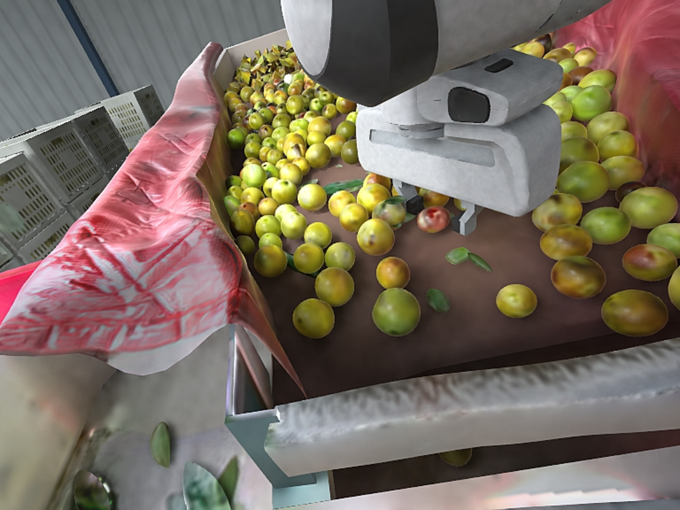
1. What's the camera depth reading for the pinkish-red fruit at (428, 222)?
roughly 14.7 inches
2. What's the camera depth reading for the surface at (587, 298)?
roughly 11.8 inches
3. What's the camera depth reading for the surface at (617, 356)?
roughly 7.0 inches
4. What's the camera depth reading for the long slab at (375, 416)?
roughly 6.8 inches
5. What's the camera depth reading for the surface at (188, 72)?
roughly 33.6 inches
6. What's the camera depth reading for the surface at (550, 268)?
roughly 12.9 inches
7. What's the distance between the long slab at (375, 416) and the pinkish-red fruit at (428, 222)?
roughly 9.6 inches
8. Calculate the distance from the surface at (589, 343) to the surface at (550, 268).
roughly 2.9 inches
